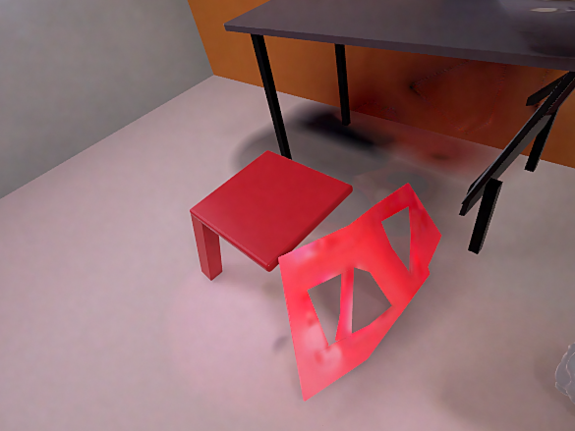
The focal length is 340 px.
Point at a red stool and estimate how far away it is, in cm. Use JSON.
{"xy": [247, 220], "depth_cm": 73.3}
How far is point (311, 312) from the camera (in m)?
0.678
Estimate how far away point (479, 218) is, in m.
0.808
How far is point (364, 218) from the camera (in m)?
0.751
